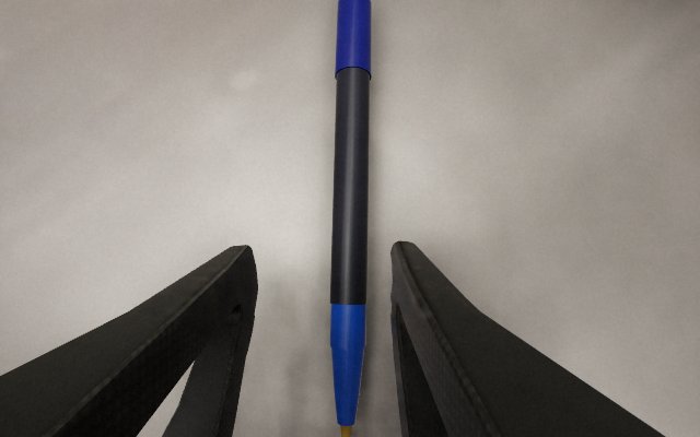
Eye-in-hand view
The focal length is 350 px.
Please report the distance between the lens and the blue pen @ [356, 38]. In inches, please. Tell me briefly.
=> 4.3 in from the camera.
Report the depth value at the point at [70, 22]. In inches, please. Tell me briefly.
=> Roughly 5.0 in from the viewpoint.
Give the depth of the point at [513, 216] relative to the camera. In inches, please. Tell me briefly.
=> 4.3 in.
Depth of the point at [391, 208] from the viewer, in inches? Tell me briefly.
=> 4.4 in.
What distance separates the blue pen @ [356, 38] from the point at [513, 216], in inches? Tell me briefly.
=> 2.9 in or so.
